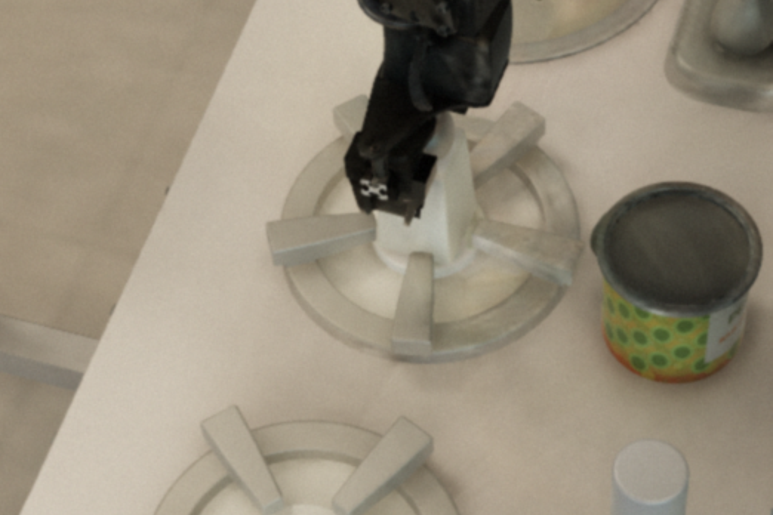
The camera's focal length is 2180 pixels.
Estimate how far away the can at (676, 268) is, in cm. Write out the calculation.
Physical span ≈ 8.3 cm
Edge pixels: (676, 182), (676, 382)
Apparent span = 382 - 182 = 200 px
Distance from the camera = focal length * physical span / apparent span = 2180 * 8.3 / 200 = 90.5 cm
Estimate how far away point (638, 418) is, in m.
0.896
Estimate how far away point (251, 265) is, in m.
0.966
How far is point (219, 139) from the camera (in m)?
1.010
